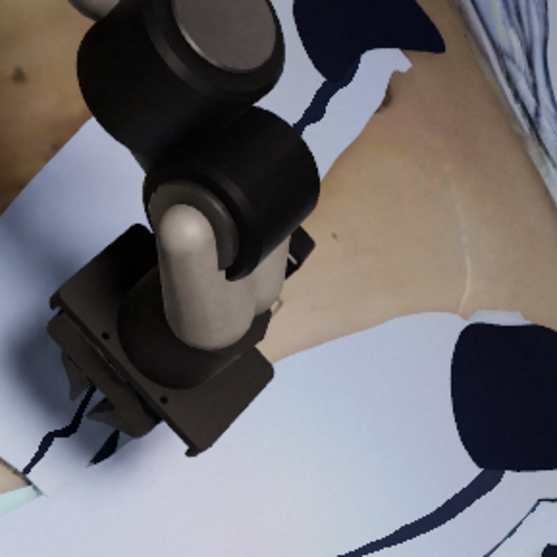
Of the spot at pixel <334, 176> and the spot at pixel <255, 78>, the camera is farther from the spot at pixel <334, 176>.
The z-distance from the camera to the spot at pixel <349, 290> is 87 cm.
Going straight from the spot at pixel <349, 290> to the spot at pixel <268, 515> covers 20 cm.
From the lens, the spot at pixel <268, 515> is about 74 cm away.
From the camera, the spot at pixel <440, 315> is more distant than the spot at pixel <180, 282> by 43 cm.
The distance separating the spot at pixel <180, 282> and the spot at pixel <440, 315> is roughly 46 cm.
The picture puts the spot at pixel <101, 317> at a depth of 54 cm.
